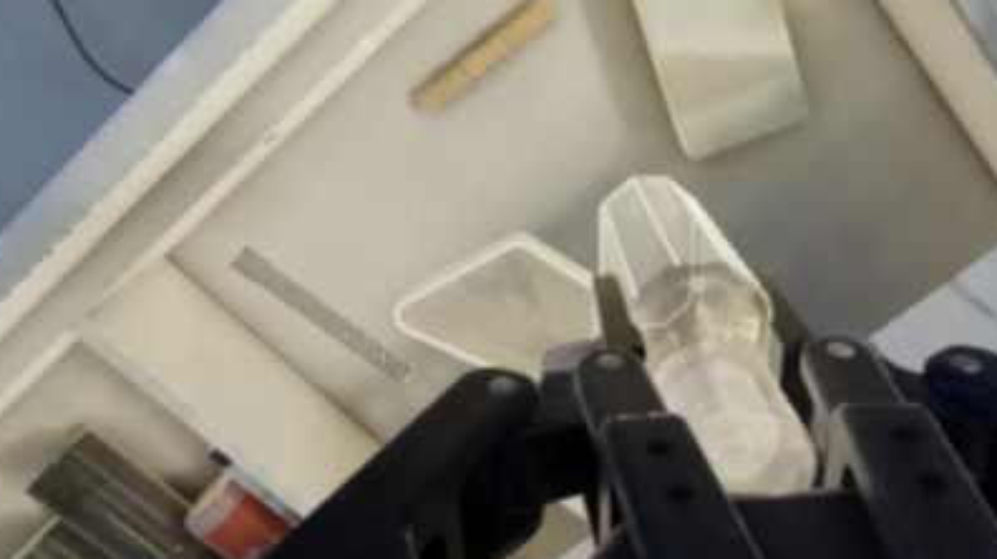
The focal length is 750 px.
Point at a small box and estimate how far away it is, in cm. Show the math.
Position in the image: (726, 33)
Opposite edges: (649, 54), (782, 11)
Apparent span = sqrt((782 - 649)^2 + (54 - 11)^2) = 140 px
Physical span: about 5.9 cm
Distance from the camera = focal length * physical span / apparent span = 750 * 5.9 / 140 = 31.6 cm
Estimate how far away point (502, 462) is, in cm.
11.9
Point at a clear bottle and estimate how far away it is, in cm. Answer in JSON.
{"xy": [663, 295], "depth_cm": 14.0}
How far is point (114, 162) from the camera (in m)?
0.244
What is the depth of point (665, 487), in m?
0.089
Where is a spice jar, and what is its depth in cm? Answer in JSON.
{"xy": [132, 537], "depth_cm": 39.9}
